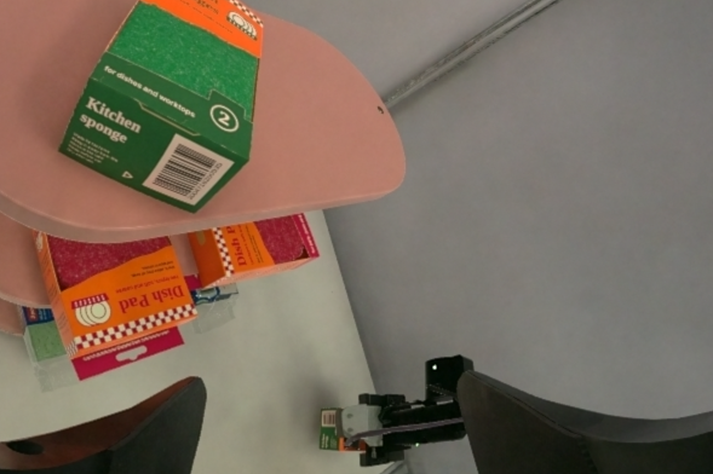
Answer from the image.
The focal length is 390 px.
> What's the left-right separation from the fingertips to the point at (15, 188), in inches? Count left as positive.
4.7
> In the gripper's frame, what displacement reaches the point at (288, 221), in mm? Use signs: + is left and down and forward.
(32, 134, 277)
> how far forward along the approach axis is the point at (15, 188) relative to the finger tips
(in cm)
3.4
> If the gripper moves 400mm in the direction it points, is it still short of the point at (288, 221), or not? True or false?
false
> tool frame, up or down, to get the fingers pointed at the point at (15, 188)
up
